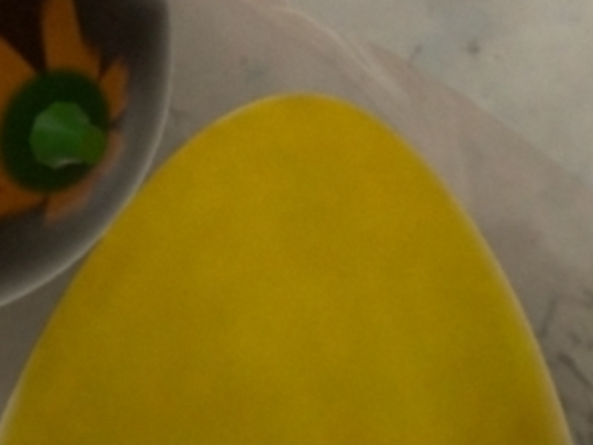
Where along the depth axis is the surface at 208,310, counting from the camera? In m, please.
0.099

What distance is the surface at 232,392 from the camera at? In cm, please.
9.4

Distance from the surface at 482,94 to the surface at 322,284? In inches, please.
3.1

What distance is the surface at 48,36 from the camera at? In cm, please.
12.3

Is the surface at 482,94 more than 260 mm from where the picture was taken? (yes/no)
No

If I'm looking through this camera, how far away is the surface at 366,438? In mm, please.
92

